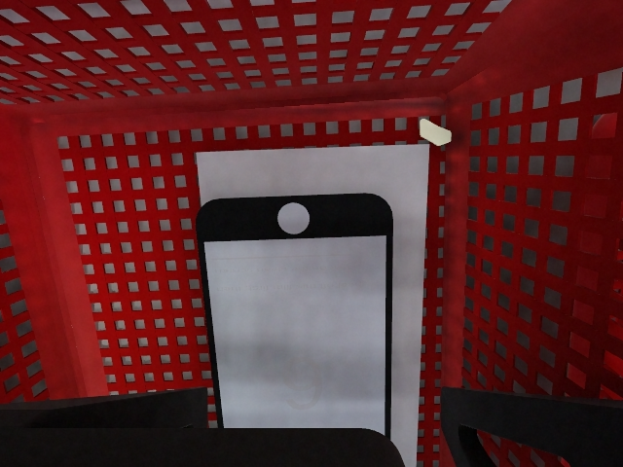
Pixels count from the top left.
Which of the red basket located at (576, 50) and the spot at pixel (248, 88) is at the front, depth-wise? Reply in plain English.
Closer: the red basket located at (576, 50)
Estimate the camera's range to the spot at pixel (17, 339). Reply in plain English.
Depth: 12.5 cm.
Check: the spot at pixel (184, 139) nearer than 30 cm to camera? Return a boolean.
true
